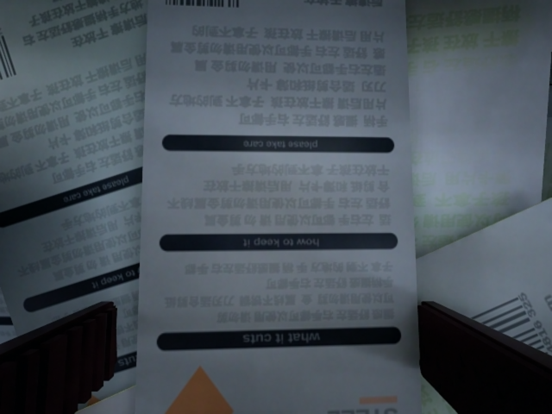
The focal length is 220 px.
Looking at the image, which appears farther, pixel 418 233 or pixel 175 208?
pixel 418 233

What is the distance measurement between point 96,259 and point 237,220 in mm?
54

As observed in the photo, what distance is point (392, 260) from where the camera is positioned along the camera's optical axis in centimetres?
7.1

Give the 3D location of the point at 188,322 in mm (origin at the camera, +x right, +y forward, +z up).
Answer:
(-27, 67, -35)

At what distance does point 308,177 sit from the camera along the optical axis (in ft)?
0.23

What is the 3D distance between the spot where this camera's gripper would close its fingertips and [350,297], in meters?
0.03

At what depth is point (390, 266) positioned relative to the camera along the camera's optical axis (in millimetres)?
71

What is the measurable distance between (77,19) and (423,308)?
0.489 ft

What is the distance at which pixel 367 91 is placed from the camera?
7.4cm

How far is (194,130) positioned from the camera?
71 mm

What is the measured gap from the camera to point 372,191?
72 millimetres

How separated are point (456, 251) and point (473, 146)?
0.04m

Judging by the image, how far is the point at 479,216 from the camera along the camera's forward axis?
8.9cm

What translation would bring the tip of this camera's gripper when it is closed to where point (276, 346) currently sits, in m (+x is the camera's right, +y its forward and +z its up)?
(0.003, 0.000, -0.002)

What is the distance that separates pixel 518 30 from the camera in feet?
0.27

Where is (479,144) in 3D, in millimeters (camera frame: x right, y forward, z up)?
(81, 87, 25)

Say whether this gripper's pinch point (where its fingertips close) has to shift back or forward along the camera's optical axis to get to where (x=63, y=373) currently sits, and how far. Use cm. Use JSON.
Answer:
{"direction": "back", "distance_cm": 1.8}

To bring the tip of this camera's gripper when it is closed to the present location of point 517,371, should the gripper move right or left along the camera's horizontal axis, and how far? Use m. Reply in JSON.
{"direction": "right", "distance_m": 0.047}

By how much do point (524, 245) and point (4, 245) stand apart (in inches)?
7.06

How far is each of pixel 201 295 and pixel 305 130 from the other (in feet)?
0.20

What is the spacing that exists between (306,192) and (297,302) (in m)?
0.04

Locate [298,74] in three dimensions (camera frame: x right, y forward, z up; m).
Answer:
(0.008, 0.073, 0.044)

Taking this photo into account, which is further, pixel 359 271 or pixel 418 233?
pixel 418 233

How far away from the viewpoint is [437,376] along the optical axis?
0.06m
